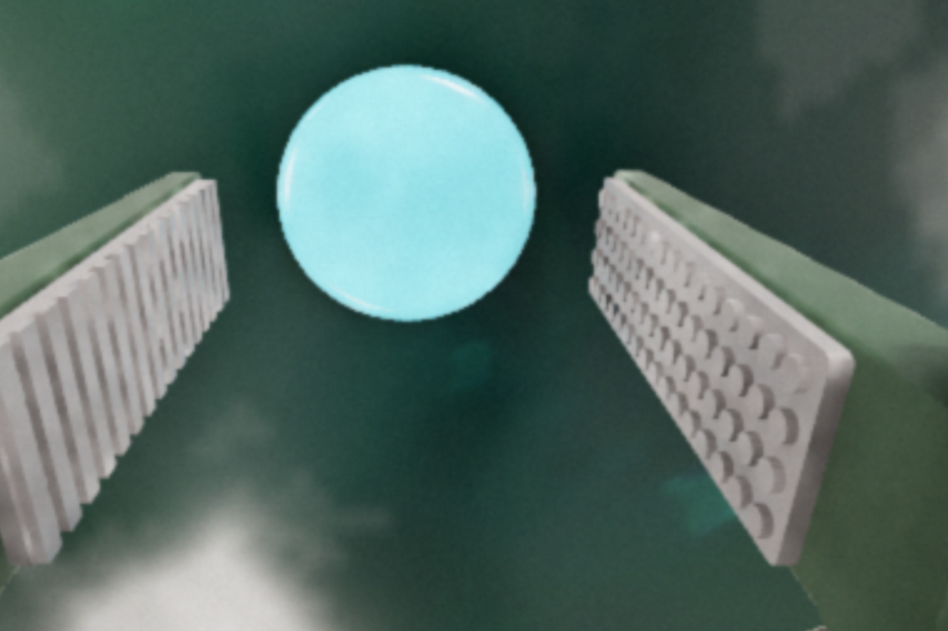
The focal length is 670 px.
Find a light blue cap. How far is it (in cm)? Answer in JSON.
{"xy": [407, 238], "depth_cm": 13.6}
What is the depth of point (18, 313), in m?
0.06
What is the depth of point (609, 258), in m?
0.11
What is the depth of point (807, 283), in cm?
6.4
